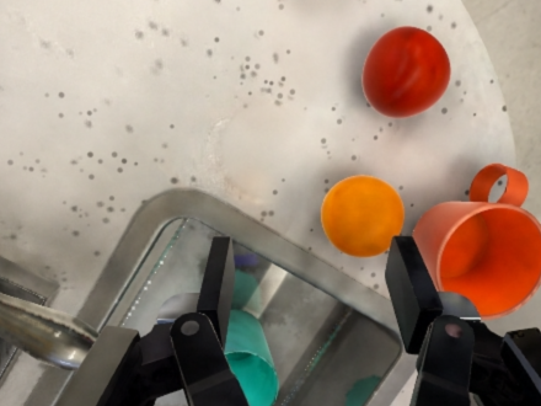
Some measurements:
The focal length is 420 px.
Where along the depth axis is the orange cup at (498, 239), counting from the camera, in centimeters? 22.7 centimeters.
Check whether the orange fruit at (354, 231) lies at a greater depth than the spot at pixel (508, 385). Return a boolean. True
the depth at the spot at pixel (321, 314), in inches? 12.2 inches.
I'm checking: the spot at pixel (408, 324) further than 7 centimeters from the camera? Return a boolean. True
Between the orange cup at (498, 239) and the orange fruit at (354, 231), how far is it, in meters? 0.094 meters.
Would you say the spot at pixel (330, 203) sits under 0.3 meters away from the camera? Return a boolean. True
